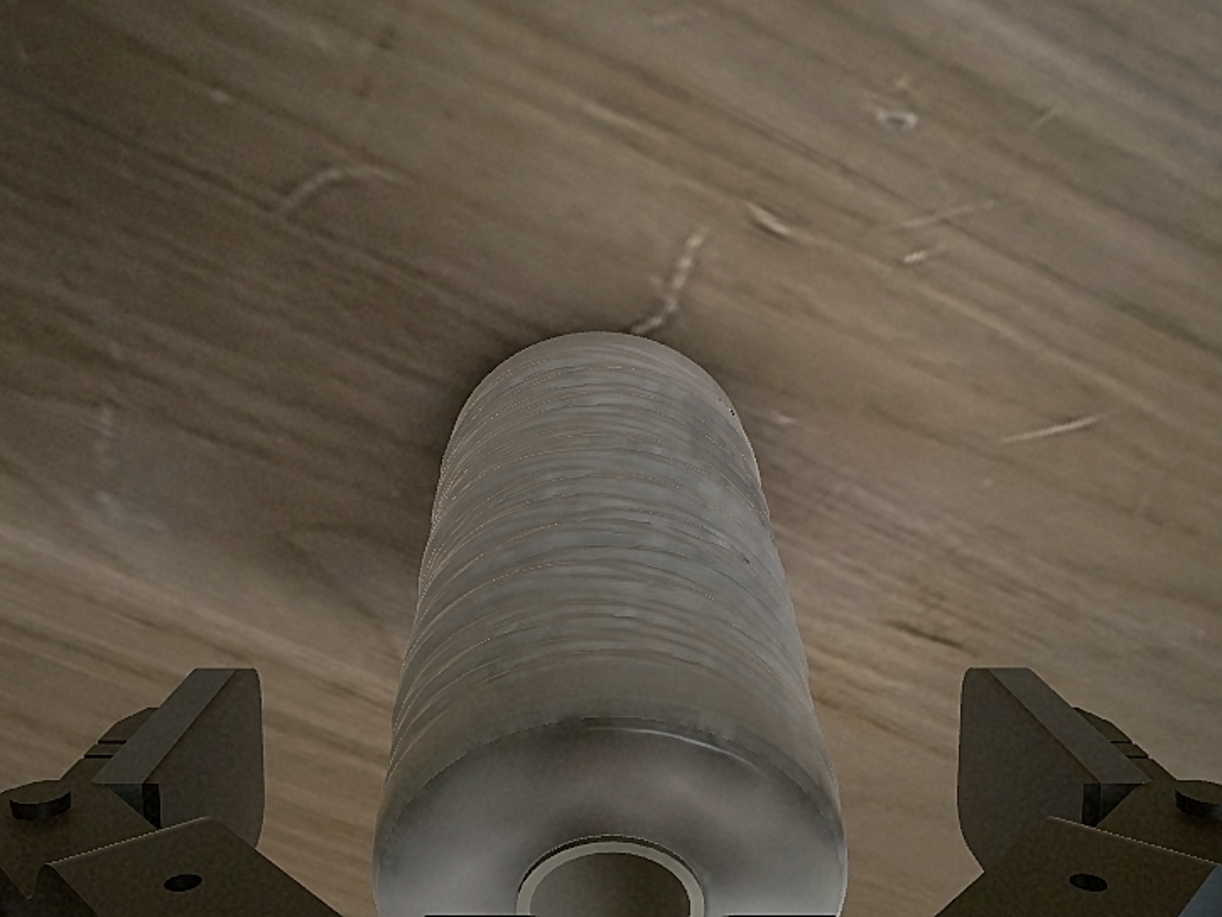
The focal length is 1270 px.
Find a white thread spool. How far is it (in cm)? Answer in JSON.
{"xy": [610, 553], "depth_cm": 14.9}
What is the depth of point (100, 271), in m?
0.208
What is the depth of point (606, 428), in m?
0.178
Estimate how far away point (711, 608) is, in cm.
14.4
